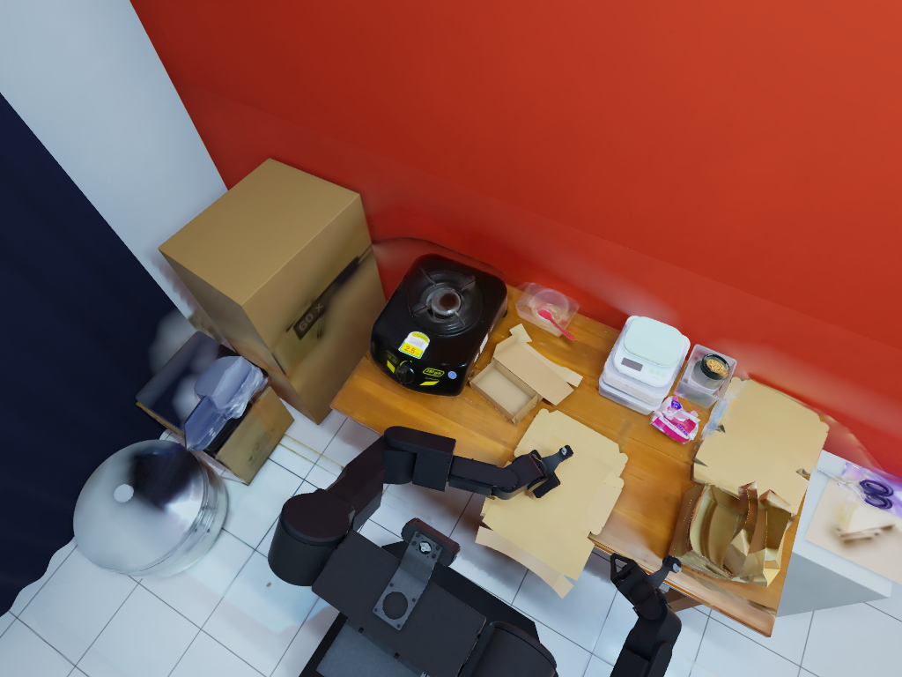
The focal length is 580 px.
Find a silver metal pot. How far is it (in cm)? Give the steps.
Location: (152, 487)
Edges: (101, 464), (197, 560)
Size in the image = sqrt((197 - 101)^2 + (560 - 464)^2) = 136 px
Physical size: about 49.5 cm
Distance = focal length * physical size / size in the image = 580 * 49.5 / 136 = 211.1 cm
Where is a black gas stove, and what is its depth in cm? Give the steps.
Location: (404, 364)
Edges: (401, 385), (471, 266)
Size in the image = sqrt((471 - 401)^2 + (385 - 266)^2) = 138 px
Physical size: about 41.8 cm
Distance = focal length * physical size / size in the image = 580 * 41.8 / 138 = 175.7 cm
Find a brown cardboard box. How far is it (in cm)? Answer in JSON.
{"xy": [521, 398], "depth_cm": 162.8}
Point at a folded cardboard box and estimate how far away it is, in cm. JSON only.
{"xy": [719, 519], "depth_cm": 137.0}
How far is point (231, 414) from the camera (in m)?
1.945
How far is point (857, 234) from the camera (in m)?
1.107
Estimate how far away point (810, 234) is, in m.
1.159
